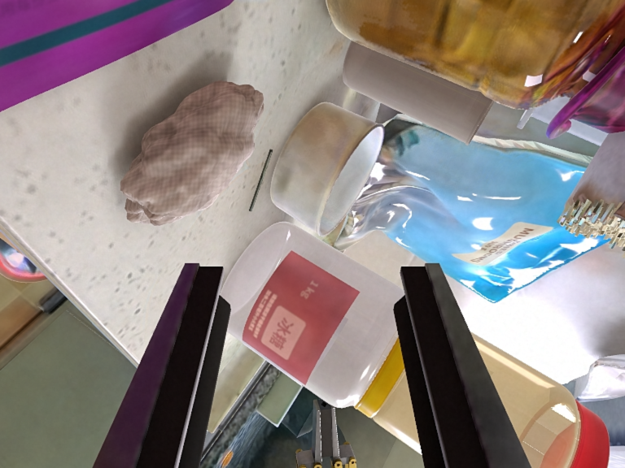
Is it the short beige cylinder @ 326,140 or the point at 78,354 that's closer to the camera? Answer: The short beige cylinder @ 326,140.
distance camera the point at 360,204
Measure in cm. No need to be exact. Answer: 53 centimeters.
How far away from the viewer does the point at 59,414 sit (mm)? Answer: 1182 millimeters.
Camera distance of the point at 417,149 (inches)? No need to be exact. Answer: 17 inches.
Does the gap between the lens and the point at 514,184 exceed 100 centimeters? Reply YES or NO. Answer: NO.
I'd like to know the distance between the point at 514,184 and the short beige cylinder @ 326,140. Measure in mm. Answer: 221 millimeters.
